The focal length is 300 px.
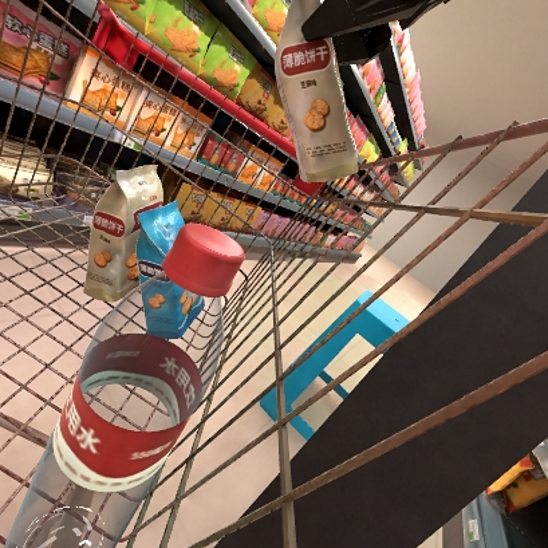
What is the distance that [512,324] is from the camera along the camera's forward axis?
29.9 cm

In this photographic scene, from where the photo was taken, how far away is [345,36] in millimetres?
275

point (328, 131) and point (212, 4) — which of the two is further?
point (212, 4)

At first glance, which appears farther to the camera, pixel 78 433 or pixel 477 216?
pixel 78 433

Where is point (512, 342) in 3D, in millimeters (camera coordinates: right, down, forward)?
(227, 61, 298)

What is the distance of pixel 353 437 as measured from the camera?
391mm

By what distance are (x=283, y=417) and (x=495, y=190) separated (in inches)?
4.98

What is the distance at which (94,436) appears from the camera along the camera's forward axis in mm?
136

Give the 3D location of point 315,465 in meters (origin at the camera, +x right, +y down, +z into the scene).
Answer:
(0.053, 0.242, 0.419)

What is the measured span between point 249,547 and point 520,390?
420 millimetres

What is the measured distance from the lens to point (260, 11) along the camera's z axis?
1060 millimetres

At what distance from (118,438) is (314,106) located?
0.24 meters

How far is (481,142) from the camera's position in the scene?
13.4 centimetres

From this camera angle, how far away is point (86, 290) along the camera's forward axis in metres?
0.36

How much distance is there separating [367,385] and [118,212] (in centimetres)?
35.1

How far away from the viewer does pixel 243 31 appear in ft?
3.82

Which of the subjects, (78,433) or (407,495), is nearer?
(78,433)
